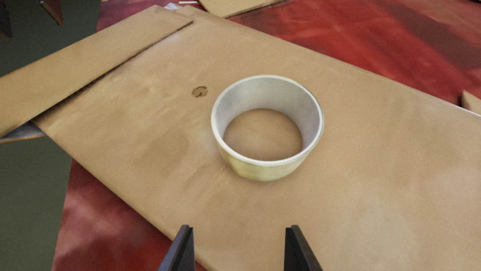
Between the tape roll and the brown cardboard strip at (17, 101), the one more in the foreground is the tape roll.
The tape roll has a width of 8.5 centimetres.
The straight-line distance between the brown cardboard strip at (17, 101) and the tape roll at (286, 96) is 30.4 centimetres.
